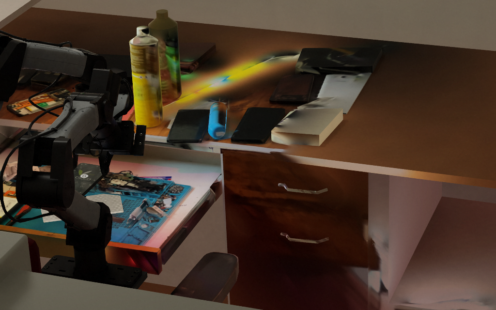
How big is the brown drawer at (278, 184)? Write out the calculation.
Real span ~ 33.9 cm
Endpoints: (223, 177), (368, 196)
Apparent span = sqrt((368 - 223)**2 + (196 - 177)**2) = 146 px
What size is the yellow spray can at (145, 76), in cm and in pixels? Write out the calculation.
Real span ~ 24.1 cm
Endpoints: (142, 25), (149, 126)
Apparent span = sqrt((149 - 142)**2 + (126 - 25)**2) = 101 px
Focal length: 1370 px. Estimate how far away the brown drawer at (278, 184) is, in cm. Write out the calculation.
Distance = focal length * real span / apparent span = 1370 * 33.9 / 146 = 318.1 cm
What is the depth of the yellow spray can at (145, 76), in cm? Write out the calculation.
Distance = focal length * real span / apparent span = 1370 * 24.1 / 101 = 326.9 cm
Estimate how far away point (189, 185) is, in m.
3.156
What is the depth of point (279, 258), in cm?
317.8
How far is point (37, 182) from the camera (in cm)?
247.2
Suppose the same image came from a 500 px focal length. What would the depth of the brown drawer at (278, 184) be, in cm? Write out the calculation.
Distance = focal length * real span / apparent span = 500 * 33.9 / 146 = 116.1 cm
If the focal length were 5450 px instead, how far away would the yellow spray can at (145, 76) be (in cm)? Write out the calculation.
Distance = focal length * real span / apparent span = 5450 * 24.1 / 101 = 1300.4 cm
